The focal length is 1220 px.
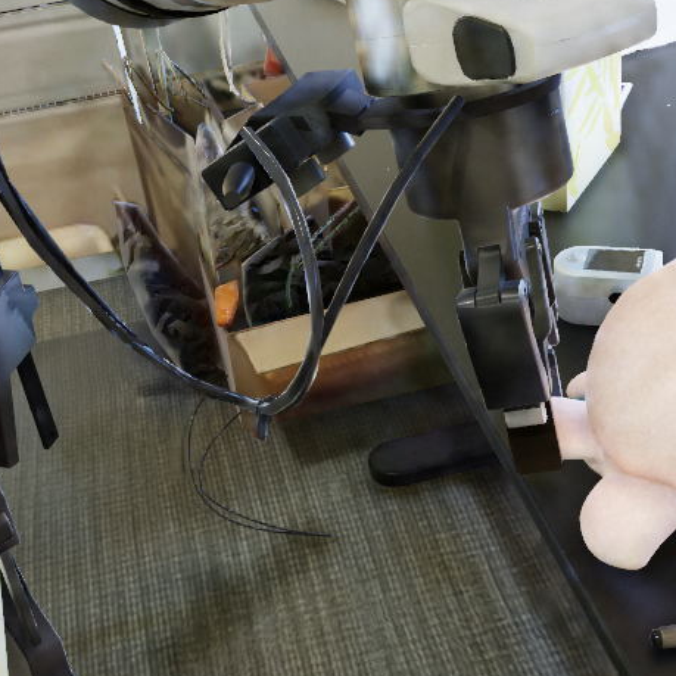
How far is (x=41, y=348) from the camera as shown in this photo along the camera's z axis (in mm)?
2143

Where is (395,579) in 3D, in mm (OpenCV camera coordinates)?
(74, 312, 1570)

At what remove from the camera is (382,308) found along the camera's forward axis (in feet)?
5.78

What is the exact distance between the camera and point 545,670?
141.7 cm

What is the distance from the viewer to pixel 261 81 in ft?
7.26

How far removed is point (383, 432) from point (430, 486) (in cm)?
14.8

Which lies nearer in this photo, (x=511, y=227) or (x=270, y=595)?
(x=511, y=227)

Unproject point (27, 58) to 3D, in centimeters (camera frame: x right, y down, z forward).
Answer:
(-52.0, -46.8, 205.7)

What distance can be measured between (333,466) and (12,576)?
48.59 inches

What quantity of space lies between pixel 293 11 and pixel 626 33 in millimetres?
824

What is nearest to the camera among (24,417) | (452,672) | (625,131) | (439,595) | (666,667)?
(666,667)

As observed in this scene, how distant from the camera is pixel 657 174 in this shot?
85.4cm

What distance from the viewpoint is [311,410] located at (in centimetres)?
186.7

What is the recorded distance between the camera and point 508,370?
0.51 metres

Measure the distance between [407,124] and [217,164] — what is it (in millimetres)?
81

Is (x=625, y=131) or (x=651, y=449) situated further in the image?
(x=625, y=131)

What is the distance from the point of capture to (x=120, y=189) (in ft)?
7.26

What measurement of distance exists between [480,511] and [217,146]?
2.654ft

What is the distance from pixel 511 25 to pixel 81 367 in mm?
1716

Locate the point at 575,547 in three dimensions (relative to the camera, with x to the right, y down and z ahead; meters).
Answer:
(0.109, 0.096, 0.560)

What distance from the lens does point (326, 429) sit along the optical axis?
6.076 feet

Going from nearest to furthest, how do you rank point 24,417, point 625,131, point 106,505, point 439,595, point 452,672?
point 625,131 < point 452,672 < point 439,595 < point 106,505 < point 24,417

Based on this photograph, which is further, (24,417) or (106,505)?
(24,417)
